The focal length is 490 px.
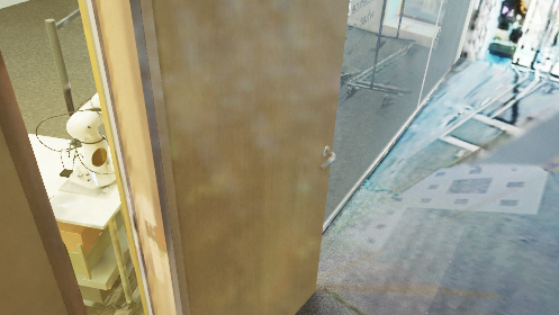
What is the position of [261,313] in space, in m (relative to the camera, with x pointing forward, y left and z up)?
(2.242, 0.084, -0.726)

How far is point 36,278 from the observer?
1064 millimetres

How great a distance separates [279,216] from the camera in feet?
6.62

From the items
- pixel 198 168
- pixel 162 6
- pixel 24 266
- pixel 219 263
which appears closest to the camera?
pixel 24 266

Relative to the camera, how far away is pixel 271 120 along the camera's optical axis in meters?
1.69

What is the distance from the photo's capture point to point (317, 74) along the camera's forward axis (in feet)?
6.02

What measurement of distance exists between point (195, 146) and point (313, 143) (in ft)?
2.40

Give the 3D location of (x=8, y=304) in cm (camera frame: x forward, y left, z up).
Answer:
(101.9, 57.8, -31.3)

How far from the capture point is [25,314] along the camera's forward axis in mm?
1068

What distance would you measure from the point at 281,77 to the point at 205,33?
426mm

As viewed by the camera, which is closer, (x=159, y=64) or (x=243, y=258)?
(x=159, y=64)

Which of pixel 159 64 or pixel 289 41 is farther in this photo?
pixel 289 41

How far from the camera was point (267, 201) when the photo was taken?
1.88 meters

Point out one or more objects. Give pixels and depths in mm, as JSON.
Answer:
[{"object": "door", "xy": [278, 104], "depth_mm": 1684}]

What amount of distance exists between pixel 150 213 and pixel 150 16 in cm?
56.9

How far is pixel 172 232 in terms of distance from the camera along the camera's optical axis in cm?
144.3

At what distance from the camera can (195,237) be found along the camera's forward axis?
5.147ft

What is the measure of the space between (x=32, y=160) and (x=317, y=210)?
5.090 ft
